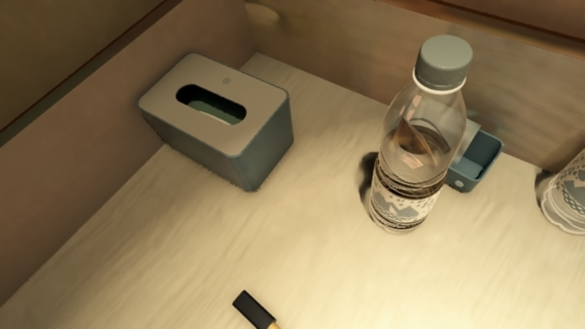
Work out whether the rod at (243,304) or the blue grey tissue box at (266,158) is the more distant one. -> The blue grey tissue box.
From the bottle at (400,199), how far is the rod at (243,304)? -> 18.7cm.
Give the depth of the bottle at (400,199) relative to the camera. -> 31.7cm.
